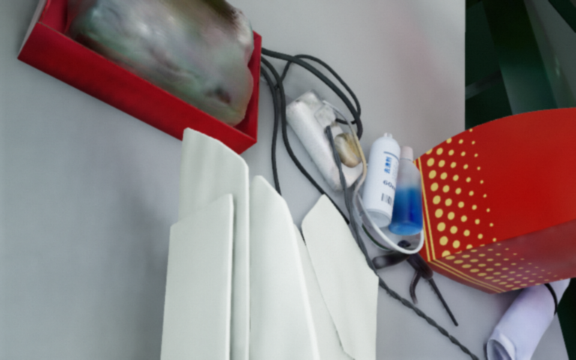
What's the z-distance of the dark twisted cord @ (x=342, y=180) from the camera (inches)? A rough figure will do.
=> 25
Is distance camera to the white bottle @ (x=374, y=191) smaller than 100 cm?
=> Yes
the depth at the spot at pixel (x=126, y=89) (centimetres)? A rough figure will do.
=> 46
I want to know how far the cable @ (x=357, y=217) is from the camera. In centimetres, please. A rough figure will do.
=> 67
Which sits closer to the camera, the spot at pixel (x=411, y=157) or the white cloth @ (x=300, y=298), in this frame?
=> white cloth @ (x=300, y=298)
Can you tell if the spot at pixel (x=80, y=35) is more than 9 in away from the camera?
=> Yes
